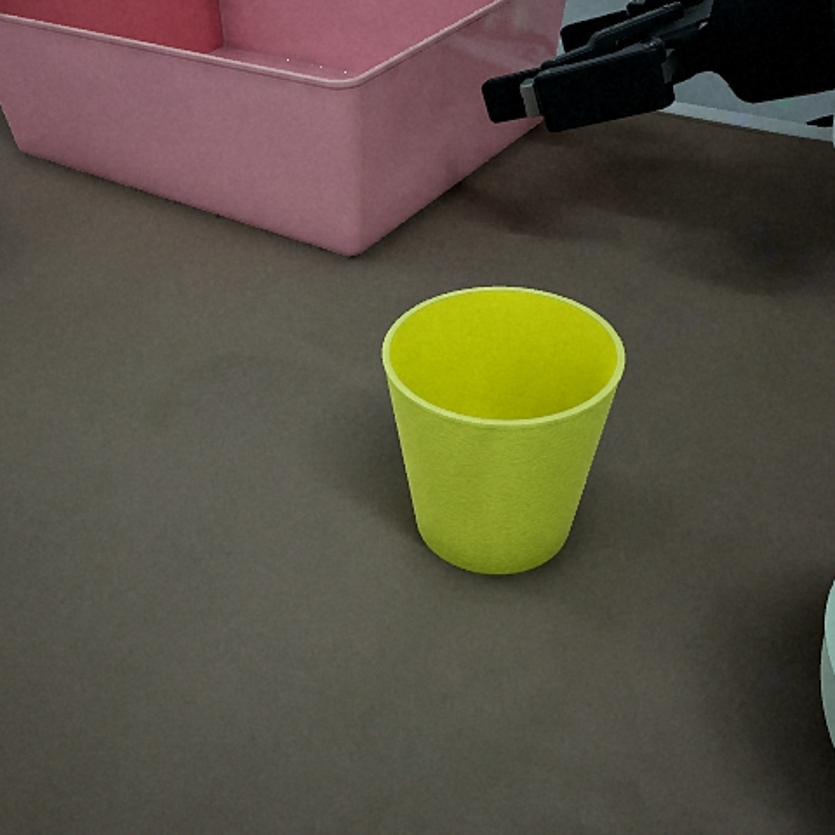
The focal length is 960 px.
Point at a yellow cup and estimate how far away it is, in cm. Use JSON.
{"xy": [491, 463], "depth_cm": 29.8}
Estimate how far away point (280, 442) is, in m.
0.41
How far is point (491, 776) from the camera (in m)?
0.28
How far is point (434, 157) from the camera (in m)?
0.54
